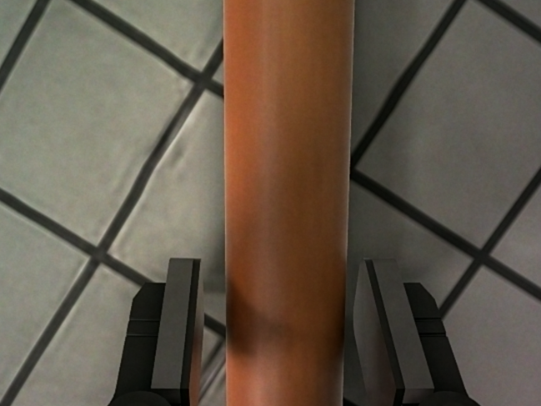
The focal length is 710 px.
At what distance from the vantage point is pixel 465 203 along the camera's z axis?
0.548 ft

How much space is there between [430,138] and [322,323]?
50 millimetres

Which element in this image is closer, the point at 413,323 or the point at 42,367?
the point at 413,323

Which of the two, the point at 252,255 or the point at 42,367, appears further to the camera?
the point at 42,367

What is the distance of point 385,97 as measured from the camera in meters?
0.162

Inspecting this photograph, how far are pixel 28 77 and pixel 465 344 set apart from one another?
11.9 cm

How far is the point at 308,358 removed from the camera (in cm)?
14.5

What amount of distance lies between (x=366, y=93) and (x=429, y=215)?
32 millimetres

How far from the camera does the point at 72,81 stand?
15.7 cm

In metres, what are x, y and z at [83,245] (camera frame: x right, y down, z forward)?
(-0.043, 0.010, 0.164)

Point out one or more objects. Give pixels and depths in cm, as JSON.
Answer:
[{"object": "reddish-brown rod", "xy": [310, 30], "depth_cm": 13.2}]

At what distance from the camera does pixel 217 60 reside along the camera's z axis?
158 mm

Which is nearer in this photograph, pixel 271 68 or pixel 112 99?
pixel 271 68

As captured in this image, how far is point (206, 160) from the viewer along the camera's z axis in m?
0.162

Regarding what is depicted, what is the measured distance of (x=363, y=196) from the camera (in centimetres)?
16.6

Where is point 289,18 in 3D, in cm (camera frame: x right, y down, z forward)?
(0.3, -3.4, 13.1)

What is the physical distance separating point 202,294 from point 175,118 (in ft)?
0.130

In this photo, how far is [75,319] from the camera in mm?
168
